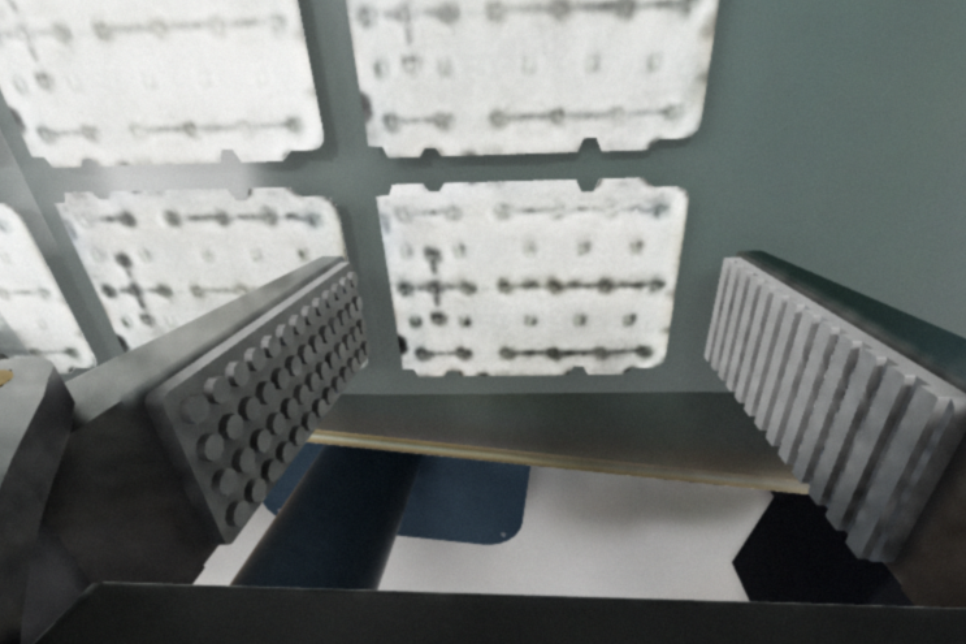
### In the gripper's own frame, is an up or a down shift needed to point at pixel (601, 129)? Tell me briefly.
It's up in the gripper's frame.

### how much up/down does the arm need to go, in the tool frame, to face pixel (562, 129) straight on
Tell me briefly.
Shift 0.034 m up to line up.

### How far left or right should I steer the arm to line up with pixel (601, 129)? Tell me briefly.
Should be 0.013 m right.

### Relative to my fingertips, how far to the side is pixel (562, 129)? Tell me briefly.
Maybe 0.005 m right.

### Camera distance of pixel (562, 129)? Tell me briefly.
That's 0.093 m.

